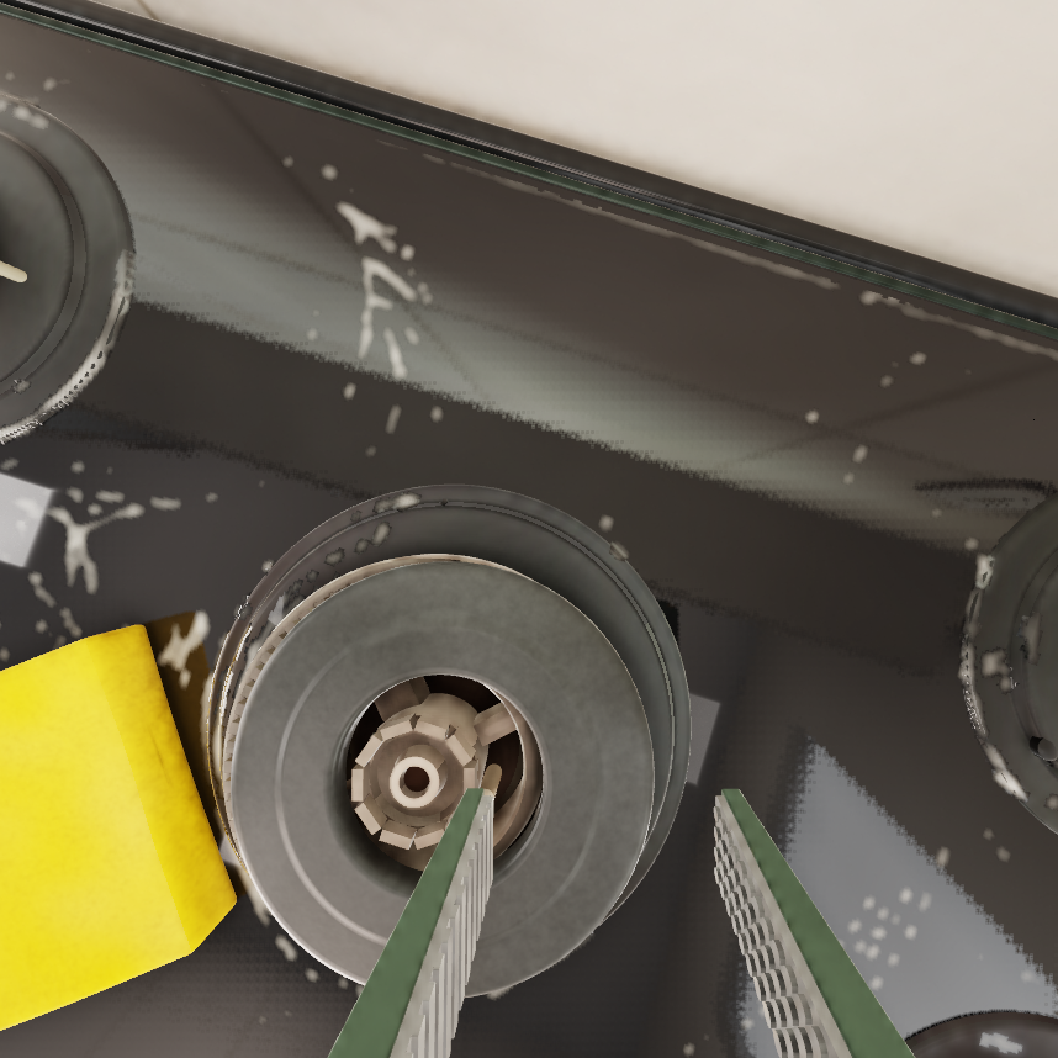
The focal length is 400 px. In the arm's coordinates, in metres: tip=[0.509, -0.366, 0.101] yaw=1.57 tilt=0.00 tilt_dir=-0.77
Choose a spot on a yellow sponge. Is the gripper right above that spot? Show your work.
Yellow sponge: at (78, 798)
Where the gripper would land: (599, 781)
Gap right in the picture ~ -0.186 m
Gap up in the picture ~ -0.015 m
Picture right, in the arm's axes = (cos(yaw), sin(yaw)) = (cos(1.57), sin(1.57)) = (0.001, 1.000)
Picture up, in the arm's axes = (-sin(yaw), cos(yaw)) = (-1.000, 0.001)
Move = gap right * picture right + gap up * picture up = -0.186 * (0.001, 1.000) + (-0.015) * (-1.000, 0.001) = (0.015, -0.186) m
Goal = tip + move = (0.509, -0.366) + (0.015, -0.186) = (0.524, -0.552) m
Length of the move = sqrt(0.015**2 + (-0.186)**2) = 0.187 m
Lined up (within 0.02 m)? 0.187 >= 0.02, so no
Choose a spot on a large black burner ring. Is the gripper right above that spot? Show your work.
Large black burner ring: at (535, 921)
Where the gripper would land: (599, 781)
Gap right in the picture ~ -0.021 m
Gap up in the picture ~ -0.043 m
Picture right, in the arm's axes = (cos(yaw), sin(yaw)) = (cos(1.57), sin(1.57)) = (0.001, 1.000)
Picture up, in the arm's axes = (-sin(yaw), cos(yaw)) = (-1.000, 0.001)
Move = gap right * picture right + gap up * picture up = -0.021 * (0.001, 1.000) + (-0.043) * (-1.000, 0.001) = (0.043, -0.021) m
Goal = tip + move = (0.509, -0.366) + (0.043, -0.021) = (0.552, -0.387) m
Length of the move = sqrt(0.043**2 + (-0.021)**2) = 0.048 m
Lined up (within 0.02 m)? 0.048 >= 0.02, so no
